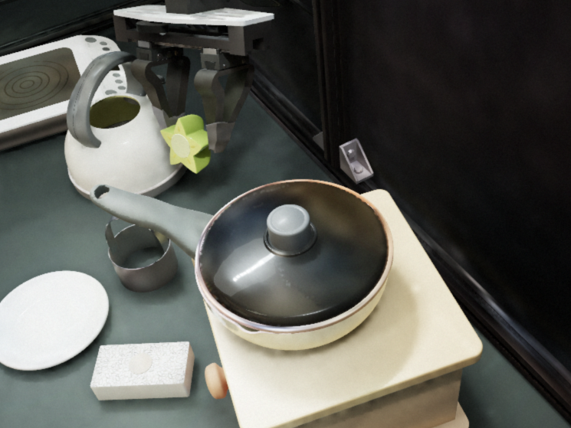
Estimate the camera's range to the small white box @ column 171, row 364.

approximately 20.0 inches

Can you tell how far the cookware @ column 294, row 272 is from the camera?

approximately 14.9 inches

The white round plate @ column 62, row 301 or the point at column 22, row 159: which one is nearer the camera?

the white round plate @ column 62, row 301

Please compare the dark grey cylinder @ column 146, row 238 and the point at column 559, row 93 and say which is nearer to the camera.

the point at column 559, row 93

For this photo, is the point at column 310, row 60 or the point at column 320, row 351 closer to the camera?

the point at column 320, row 351

Now find how far the white round plate @ column 62, row 301 is from the point at column 320, row 351.

approximately 11.2 inches

Note to self: check how much farther the point at column 85, row 243 is from the camera than the point at column 41, row 390.

approximately 4.2 inches

